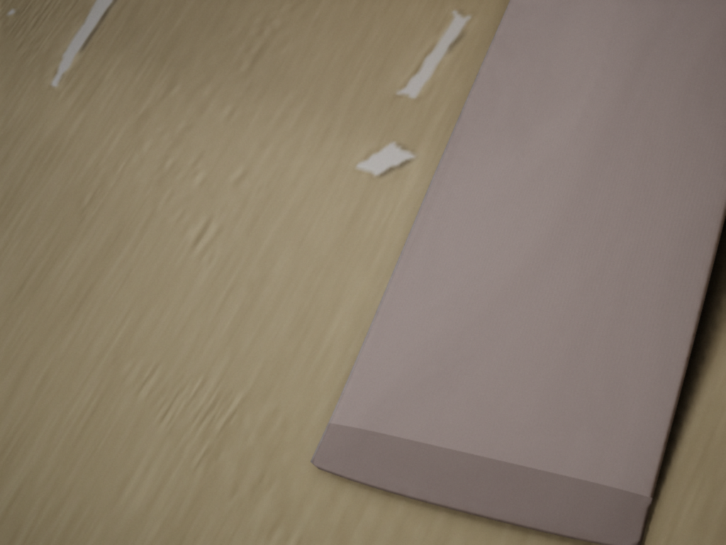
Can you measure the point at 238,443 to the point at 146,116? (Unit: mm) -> 116 millimetres
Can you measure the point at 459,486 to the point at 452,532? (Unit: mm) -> 10 millimetres
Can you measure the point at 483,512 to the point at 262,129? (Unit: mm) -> 136 millimetres
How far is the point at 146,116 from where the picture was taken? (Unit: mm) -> 409 millimetres
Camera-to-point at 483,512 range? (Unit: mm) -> 304 millimetres
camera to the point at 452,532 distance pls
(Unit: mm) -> 307 millimetres
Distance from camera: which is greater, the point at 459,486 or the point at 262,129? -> the point at 262,129
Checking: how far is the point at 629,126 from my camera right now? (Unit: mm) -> 328 millimetres
